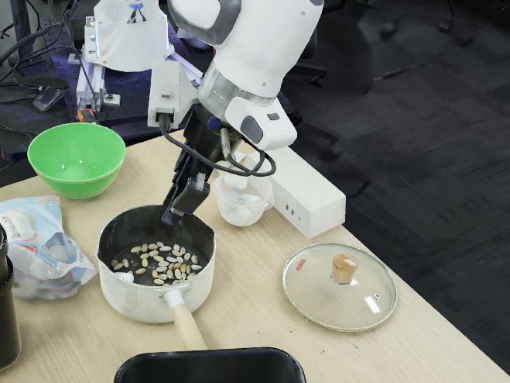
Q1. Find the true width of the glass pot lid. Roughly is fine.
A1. Around 17 centimetres

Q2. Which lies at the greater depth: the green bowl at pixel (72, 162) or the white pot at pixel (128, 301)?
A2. The green bowl

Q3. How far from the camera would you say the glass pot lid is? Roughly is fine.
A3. Around 93 centimetres

